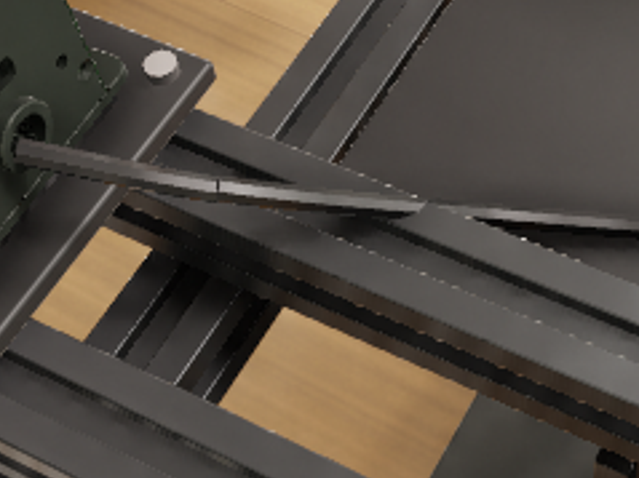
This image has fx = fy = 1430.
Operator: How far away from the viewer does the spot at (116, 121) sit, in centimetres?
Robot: 37.8
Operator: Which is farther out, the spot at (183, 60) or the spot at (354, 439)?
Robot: spot at (354, 439)
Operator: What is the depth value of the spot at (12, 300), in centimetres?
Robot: 35.1
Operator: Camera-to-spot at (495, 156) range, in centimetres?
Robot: 39.6
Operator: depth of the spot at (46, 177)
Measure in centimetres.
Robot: 35.7
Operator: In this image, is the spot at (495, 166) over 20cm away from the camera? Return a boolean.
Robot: True
